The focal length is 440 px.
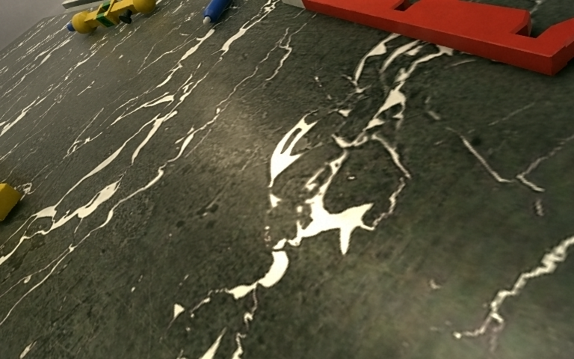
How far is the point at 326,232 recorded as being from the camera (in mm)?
107

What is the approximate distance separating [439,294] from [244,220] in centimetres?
6.0

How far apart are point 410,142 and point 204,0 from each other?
0.835 ft

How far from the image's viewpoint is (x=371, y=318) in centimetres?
8.6

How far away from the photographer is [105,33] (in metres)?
0.415

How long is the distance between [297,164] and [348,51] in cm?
5.7

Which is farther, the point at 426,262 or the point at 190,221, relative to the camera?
the point at 190,221

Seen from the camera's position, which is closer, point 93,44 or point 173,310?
point 173,310

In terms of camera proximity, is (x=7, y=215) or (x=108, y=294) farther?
(x=7, y=215)

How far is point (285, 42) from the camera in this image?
0.198 metres

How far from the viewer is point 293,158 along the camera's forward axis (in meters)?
0.135

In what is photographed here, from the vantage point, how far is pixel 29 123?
0.319m

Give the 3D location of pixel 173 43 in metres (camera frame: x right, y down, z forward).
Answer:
(-0.073, -0.088, 0.282)

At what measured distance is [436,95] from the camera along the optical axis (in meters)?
0.123

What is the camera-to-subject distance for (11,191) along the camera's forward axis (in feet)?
0.705

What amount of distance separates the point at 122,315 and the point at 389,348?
78mm

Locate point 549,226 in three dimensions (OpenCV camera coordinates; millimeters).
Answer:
(49, 9, 82)
